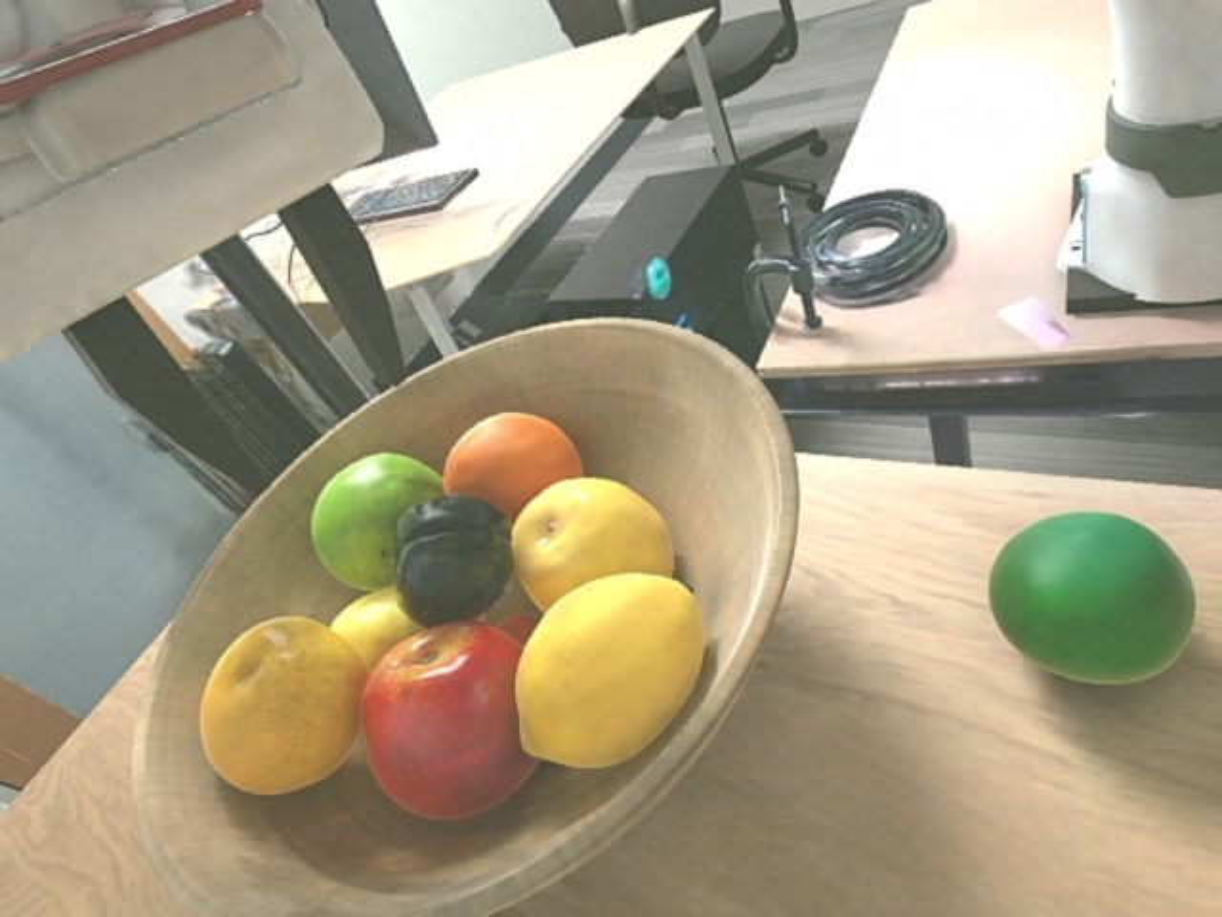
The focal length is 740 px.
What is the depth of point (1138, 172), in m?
0.55
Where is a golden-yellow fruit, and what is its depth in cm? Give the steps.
Position in the image: (279, 719)
Opposite edges: (212, 672), (355, 743)
Size in pixels = √((355 - 212)² + (743 - 672)²) = 160 px
Actual size ≈ 6.9 cm
Depth = focal length · actual size / size in pixels = 740 · 6.9 / 160 = 31.9 cm
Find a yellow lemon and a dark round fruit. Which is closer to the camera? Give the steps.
Yellow lemon: at (596, 639), depth ≈ 27.9 cm
Dark round fruit: at (461, 566), depth ≈ 33.1 cm
Comparison: 27.9 < 33.1
Closer: yellow lemon
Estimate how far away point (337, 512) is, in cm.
37.6
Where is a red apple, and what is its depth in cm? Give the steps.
Position in the image: (455, 711)
Opposite edges: (434, 626), (461, 819)
Size in pixels = √((461 - 434)² + (819 - 626)²) = 195 px
Actual size ≈ 8.0 cm
Depth = focal length · actual size / size in pixels = 740 · 8.0 / 195 = 30.4 cm
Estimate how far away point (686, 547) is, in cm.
37.6
